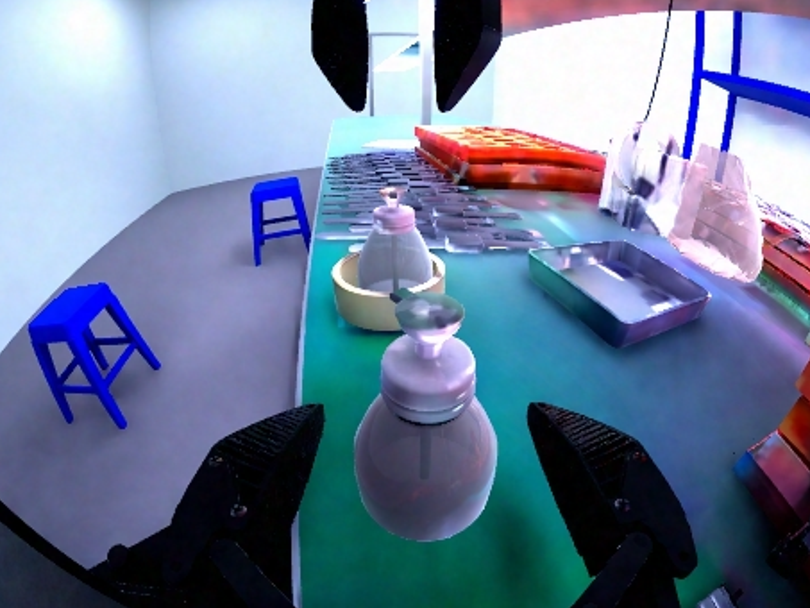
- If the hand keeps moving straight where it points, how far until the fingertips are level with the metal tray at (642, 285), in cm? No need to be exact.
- 21 centimetres.
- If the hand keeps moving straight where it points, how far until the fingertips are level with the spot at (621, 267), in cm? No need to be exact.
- 25 centimetres.
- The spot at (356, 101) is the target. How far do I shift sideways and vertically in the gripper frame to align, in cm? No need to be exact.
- Left: 4 centimetres, up: 15 centimetres.
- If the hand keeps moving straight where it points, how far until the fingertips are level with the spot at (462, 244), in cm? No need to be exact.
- 27 centimetres.
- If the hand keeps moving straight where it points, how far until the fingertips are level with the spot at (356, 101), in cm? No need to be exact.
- 9 centimetres.
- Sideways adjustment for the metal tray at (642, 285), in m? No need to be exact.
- Right: 0.25 metres.
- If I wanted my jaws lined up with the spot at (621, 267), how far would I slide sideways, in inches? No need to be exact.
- Right: 10 inches.
